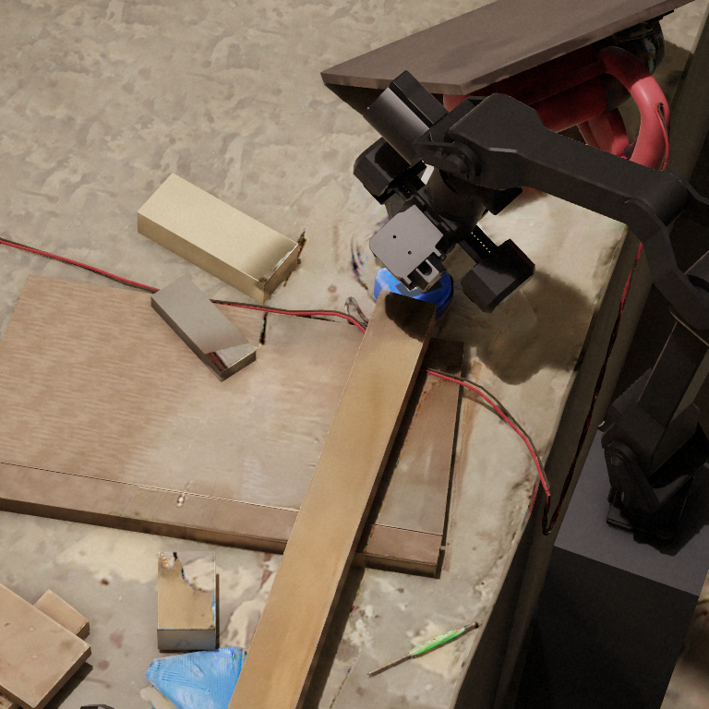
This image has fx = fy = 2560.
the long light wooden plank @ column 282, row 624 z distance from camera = 2.21 m
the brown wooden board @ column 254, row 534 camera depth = 2.30 m
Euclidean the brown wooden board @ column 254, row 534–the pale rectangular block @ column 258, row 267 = 0.29 m
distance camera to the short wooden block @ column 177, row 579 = 2.26 m
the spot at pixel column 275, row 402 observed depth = 2.39 m
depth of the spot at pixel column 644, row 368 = 3.39 m
